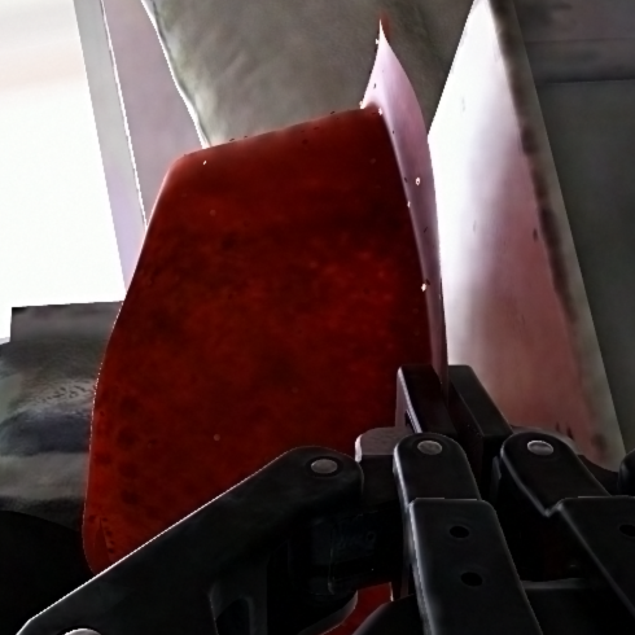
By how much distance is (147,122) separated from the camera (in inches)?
41.83

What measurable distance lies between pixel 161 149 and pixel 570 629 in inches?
40.56

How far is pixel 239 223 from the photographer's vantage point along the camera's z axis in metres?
0.185

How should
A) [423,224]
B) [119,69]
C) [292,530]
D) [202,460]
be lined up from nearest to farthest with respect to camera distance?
[292,530] < [423,224] < [202,460] < [119,69]

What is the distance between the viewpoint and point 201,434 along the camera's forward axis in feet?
0.623

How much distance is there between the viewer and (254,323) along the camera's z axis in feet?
0.597

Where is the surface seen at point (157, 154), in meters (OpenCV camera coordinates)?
(-0.227, -0.231, 1.044)

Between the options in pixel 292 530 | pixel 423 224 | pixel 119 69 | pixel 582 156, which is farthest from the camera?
pixel 119 69

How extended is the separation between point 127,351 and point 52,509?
24.8cm

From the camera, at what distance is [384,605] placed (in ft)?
0.300

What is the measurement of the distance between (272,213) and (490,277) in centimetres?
10.4

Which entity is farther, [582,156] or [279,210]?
[582,156]

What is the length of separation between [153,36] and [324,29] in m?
0.523

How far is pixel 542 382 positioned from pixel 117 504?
129mm

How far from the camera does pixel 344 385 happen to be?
0.590 ft

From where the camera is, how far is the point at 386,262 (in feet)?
0.596

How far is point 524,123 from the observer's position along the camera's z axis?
0.221 meters

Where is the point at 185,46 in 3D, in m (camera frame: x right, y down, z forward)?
(-0.135, -0.278, 0.754)

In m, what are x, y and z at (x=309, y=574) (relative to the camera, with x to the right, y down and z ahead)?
(-0.001, 0.041, 0.118)

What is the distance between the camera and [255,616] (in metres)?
0.102

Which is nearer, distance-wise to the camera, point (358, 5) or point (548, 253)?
point (548, 253)

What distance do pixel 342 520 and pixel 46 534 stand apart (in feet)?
0.956

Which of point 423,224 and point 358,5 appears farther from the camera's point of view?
point 358,5
